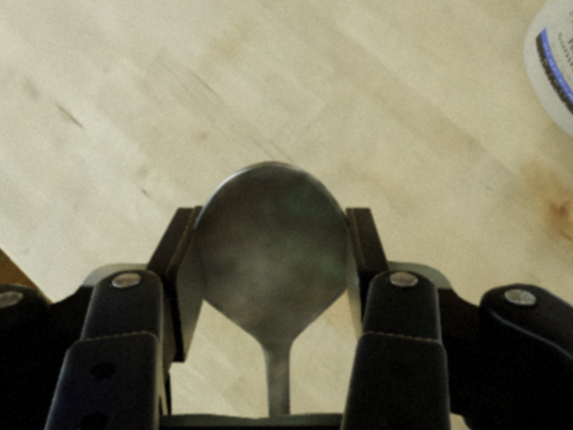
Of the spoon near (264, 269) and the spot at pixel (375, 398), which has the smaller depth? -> the spot at pixel (375, 398)
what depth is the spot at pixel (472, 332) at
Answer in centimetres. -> 9.0 cm
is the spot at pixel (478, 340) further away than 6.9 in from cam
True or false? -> false
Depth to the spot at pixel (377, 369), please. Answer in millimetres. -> 66 mm
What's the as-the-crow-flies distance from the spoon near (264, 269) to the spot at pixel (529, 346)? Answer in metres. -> 0.077 m
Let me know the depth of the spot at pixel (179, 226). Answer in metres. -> 0.125 m
